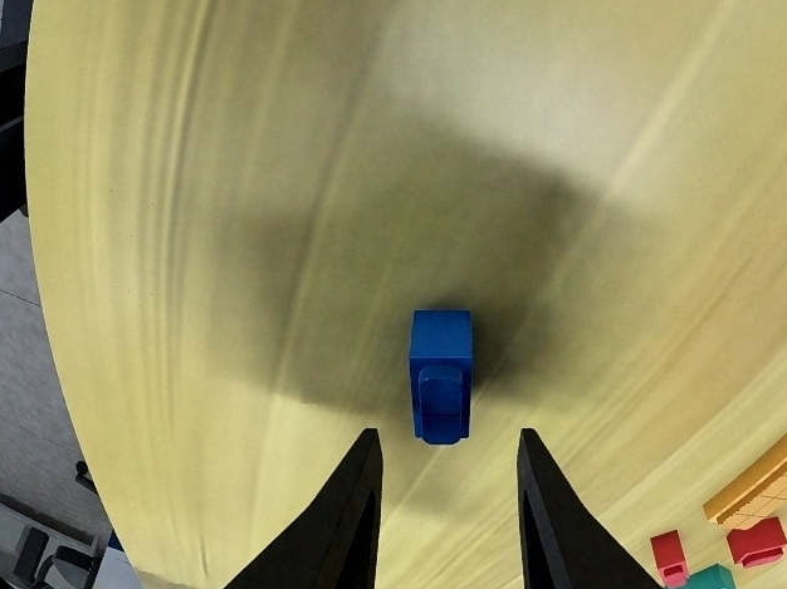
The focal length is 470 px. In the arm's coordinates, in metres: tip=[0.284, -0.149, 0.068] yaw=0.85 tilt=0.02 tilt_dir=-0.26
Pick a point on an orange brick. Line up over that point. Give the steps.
Orange brick: at (729, 505)
Going straight down, the gripper lands at: (449, 425)
Offset right in the image ≈ 0.129 m
Offset up in the image ≈ -0.083 m
Image right, in the arm's axes = (cos(yaw), sin(yaw)) = (cos(0.85), sin(0.85)) = (0.660, 0.751)
Image up, in the arm's axes = (-sin(yaw), cos(yaw)) = (-0.751, 0.660)
Move = offset right × image right + offset up × image up = 0.129 × (0.660, 0.751) + (-0.083) × (-0.751, 0.660) = (0.147, 0.042) m
New position = tip + move = (0.284, -0.149) + (0.147, 0.042) = (0.431, -0.107) m
Distance to move = √(0.147² + 0.042²) = 0.153 m
Lined up already (within 0.02 m)? 0.153 ≥ 0.02, so no
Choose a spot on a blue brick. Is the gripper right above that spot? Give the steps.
Blue brick: at (449, 392)
Going straight down, the gripper lands at: (449, 425)
Offset right in the image ≈ 0.000 m
Offset up in the image ≈ 0.012 m
Image right, in the arm's axes = (cos(yaw), sin(yaw)) = (cos(0.85), sin(0.85)) = (0.660, 0.751)
Image up, in the arm's axes = (-sin(yaw), cos(yaw)) = (-0.751, 0.660)
Move = offset right × image right + offset up × image up = 0.000 × (0.660, 0.751) + 0.012 × (-0.751, 0.660) = (-0.009, 0.008) m
New position = tip + move = (0.284, -0.149) + (-0.009, 0.008) = (0.275, -0.141) m
Distance to move = √((-0.009)² + 0.008²) = 0.012 m
Lined up (within 0.02 m)? 0.012 < 0.02, so yes
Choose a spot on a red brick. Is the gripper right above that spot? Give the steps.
Red brick: at (669, 543)
Going straight down, the gripper lands at: (449, 425)
Offset right in the image ≈ 0.113 m
Offset up in the image ≈ -0.124 m
Image right, in the arm's axes = (cos(yaw), sin(yaw)) = (cos(0.85), sin(0.85)) = (0.660, 0.751)
Image up, in the arm's axes = (-sin(yaw), cos(yaw)) = (-0.751, 0.660)
Move = offset right × image right + offset up × image up = 0.113 × (0.660, 0.751) + (-0.124) × (-0.751, 0.660) = (0.168, 0.003) m
New position = tip + move = (0.284, -0.149) + (0.168, 0.003) = (0.452, -0.146) m
Distance to move = √(0.168² + 0.003²) = 0.168 m
Lined up (within 0.02 m)? 0.168 ≥ 0.02, so no
